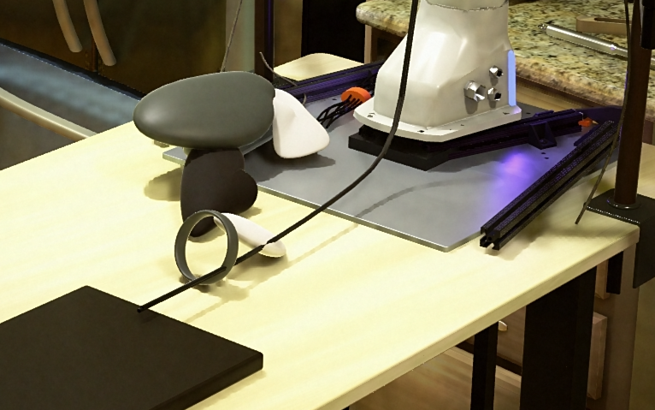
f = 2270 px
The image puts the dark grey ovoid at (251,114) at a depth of 274 cm.
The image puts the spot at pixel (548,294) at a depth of 295 cm.
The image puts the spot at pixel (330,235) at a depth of 261 cm.
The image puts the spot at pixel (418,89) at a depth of 279 cm.
